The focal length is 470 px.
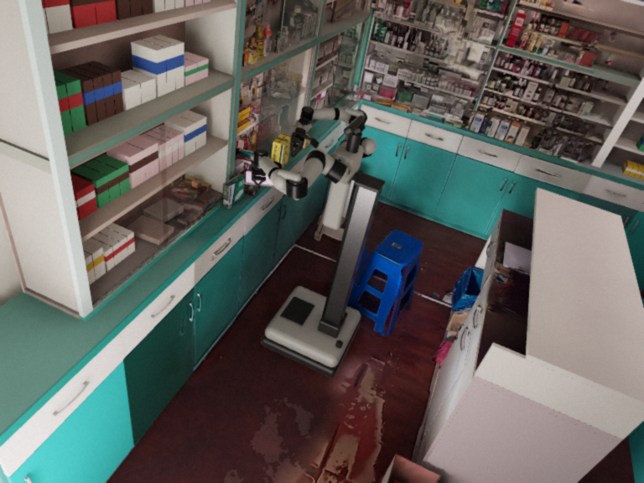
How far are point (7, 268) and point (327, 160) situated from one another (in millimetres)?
1318

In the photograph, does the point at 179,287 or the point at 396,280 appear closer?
the point at 179,287

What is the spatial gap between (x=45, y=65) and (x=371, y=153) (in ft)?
4.76

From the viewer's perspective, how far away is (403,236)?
3.11 meters

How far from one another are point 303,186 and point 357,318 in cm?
134.7

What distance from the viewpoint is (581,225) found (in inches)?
99.06

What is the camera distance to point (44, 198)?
56.61 inches

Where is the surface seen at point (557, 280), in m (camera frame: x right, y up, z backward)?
(1.042, -0.173, -2.081)

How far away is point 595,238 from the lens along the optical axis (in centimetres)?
243.7

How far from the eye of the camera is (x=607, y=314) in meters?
1.96

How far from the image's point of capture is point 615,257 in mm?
2321

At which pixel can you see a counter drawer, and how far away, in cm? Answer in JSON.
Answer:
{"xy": [186, 283], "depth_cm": 214.0}

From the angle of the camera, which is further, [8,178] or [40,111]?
[8,178]

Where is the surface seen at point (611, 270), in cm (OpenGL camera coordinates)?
(137.2, -13.7, -222.6)

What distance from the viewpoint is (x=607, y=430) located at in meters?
1.73

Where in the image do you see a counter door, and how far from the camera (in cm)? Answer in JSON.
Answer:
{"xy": [169, 338], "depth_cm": 218.0}

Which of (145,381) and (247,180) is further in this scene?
(247,180)

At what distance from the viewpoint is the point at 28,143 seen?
4.377 feet

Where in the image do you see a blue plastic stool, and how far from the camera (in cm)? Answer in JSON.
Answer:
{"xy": [388, 257], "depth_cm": 289.9}

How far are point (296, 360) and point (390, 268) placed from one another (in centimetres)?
80.0
